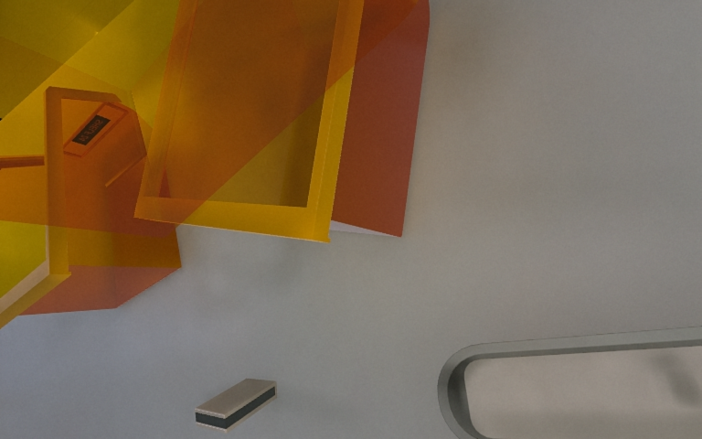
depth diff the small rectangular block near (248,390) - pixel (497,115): 4 centimeters
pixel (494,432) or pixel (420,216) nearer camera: pixel (494,432)
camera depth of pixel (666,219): 20 centimeters
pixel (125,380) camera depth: 42 centimeters
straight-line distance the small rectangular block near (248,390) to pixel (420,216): 20 centimeters
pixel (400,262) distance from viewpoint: 27 centimeters
